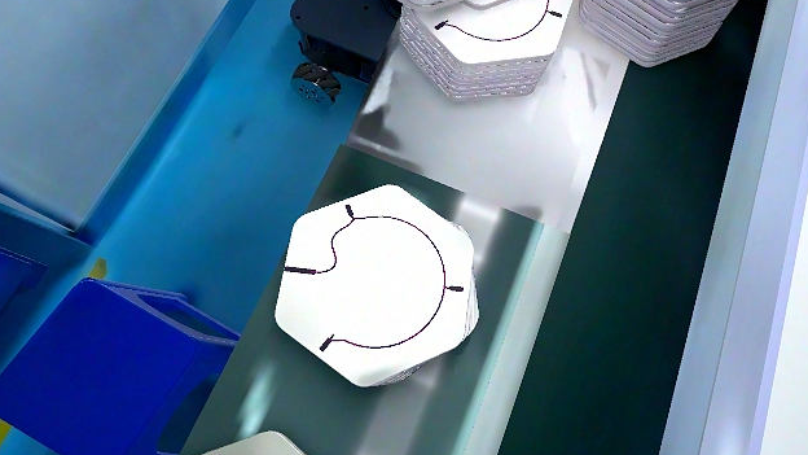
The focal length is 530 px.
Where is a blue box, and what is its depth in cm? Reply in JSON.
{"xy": [114, 346], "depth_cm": 99.5}
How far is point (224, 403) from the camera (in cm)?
69.0
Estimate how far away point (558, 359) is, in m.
0.757
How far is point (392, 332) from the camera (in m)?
0.677
